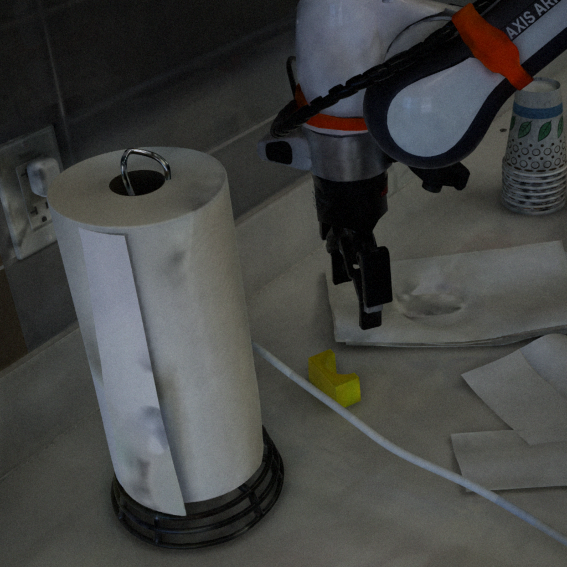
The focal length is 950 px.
Estimate, in the real 3D scene, the distance from the white paper towel roll located at column 126, row 299 to the black wire stand located at column 274, row 469. Measure in m. Approximately 0.272 m
What's the camera depth reading for the white paper sheet located at column 528, row 384? Measure in m. Approximately 1.006 m
Is the spot at column 116, row 312 out past 0.9 m from the camera? (Y/N) N
So is the black wire stand located at column 274, row 469 further from the camera than 0.54 m, would you say? (Y/N) Y
Hey, which is nearer the camera, the white cord located at column 453, row 476 or the spot at column 435, row 200? The white cord located at column 453, row 476
how far apart the spot at column 116, row 312 and the white paper sheet located at column 528, row 384
Measure in m. Approximately 0.486 m
Using depth, how far is the spot at column 133, row 50 from the spot at column 167, row 323? Measure in m. Approximately 0.346 m
I want to know how far the white cord located at column 453, row 476 is from the spot at column 204, row 353. Measure in m. Approximately 0.236 m
